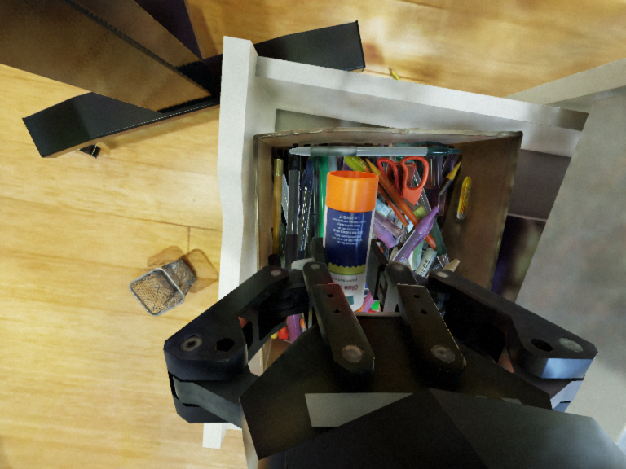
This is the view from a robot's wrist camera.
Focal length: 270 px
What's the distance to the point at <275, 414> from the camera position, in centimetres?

~6.4 cm

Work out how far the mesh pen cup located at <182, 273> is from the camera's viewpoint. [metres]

~0.654 m

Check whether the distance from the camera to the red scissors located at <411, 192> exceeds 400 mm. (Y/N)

N

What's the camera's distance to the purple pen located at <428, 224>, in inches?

~9.8 in

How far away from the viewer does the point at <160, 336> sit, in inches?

~30.1 in

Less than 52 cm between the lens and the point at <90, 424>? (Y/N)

N

